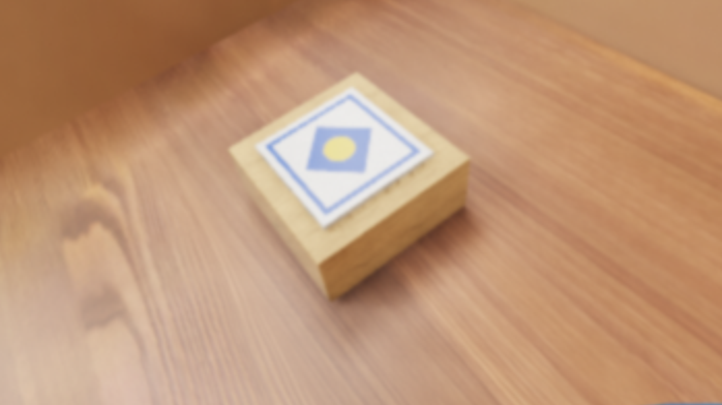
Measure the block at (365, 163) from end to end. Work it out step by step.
Physical span ~ 17.1 cm
Endpoints: (275, 229), (422, 122)
Apparent span = sqrt((422 - 275)**2 + (229 - 122)**2) = 182 px
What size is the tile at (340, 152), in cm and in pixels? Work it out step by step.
Physical span ~ 12.0 cm
Endpoints: (290, 188), (392, 117)
Apparent span = sqrt((392 - 290)**2 + (188 - 117)**2) = 124 px
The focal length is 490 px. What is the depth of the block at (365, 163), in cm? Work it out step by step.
Distance from the camera = focal length * physical span / apparent span = 490 * 17.1 / 182 = 46.0 cm
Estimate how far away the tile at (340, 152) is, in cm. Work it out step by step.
Distance from the camera = focal length * physical span / apparent span = 490 * 12.0 / 124 = 47.4 cm
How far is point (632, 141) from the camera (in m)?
0.490
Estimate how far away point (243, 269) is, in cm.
47.9
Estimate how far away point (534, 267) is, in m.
0.425
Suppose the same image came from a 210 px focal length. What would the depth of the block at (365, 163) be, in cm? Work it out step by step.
Distance from the camera = focal length * physical span / apparent span = 210 * 17.1 / 182 = 19.7 cm
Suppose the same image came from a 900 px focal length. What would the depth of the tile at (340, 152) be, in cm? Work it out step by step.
Distance from the camera = focal length * physical span / apparent span = 900 * 12.0 / 124 = 87.1 cm
